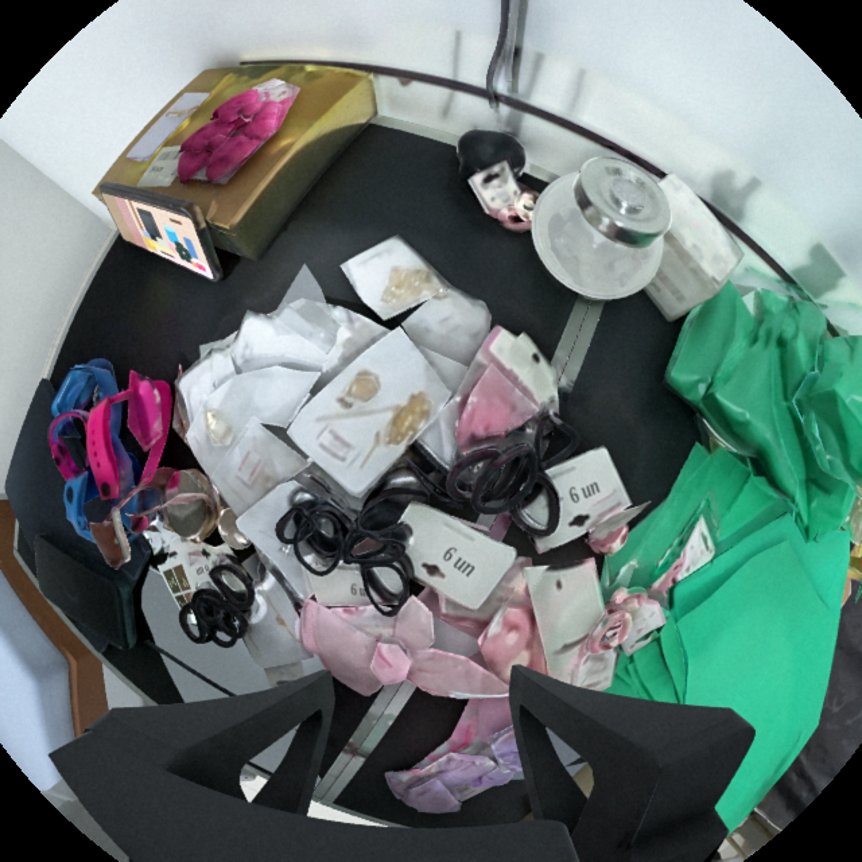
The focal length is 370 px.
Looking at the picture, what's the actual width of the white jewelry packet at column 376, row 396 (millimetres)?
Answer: About 56 mm
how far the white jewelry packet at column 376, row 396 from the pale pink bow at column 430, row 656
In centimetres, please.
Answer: About 15.0 cm
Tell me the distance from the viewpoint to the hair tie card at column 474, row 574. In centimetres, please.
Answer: About 18.3 cm
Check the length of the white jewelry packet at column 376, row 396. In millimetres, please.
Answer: About 85 mm
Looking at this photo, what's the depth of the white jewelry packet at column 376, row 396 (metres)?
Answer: About 0.201 m
